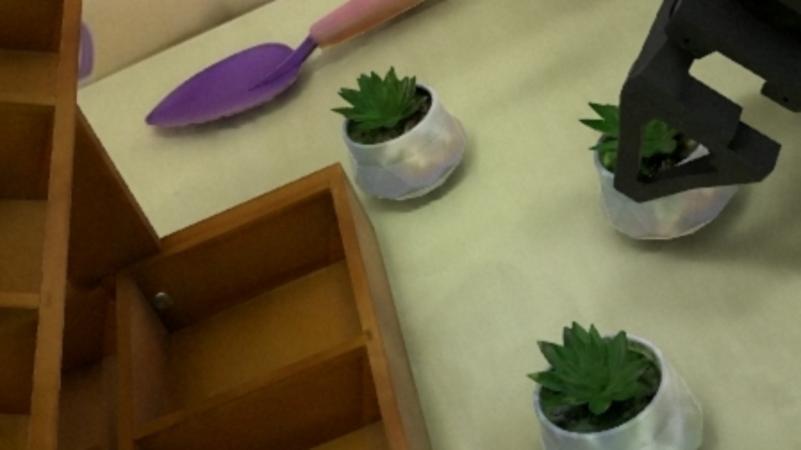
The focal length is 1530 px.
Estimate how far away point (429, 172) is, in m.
0.81
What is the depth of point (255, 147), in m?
0.94
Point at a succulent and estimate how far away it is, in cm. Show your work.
Location: (409, 159)
Opposite edges: (384, 78), (422, 194)
Size in the image = sqrt((422 - 384)**2 + (194 - 78)**2) = 122 px
Actual size ~ 6.7 cm
Depth = focal length * actual size / size in the image = 1530 * 6.7 / 122 = 84.0 cm
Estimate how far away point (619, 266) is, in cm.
72.0
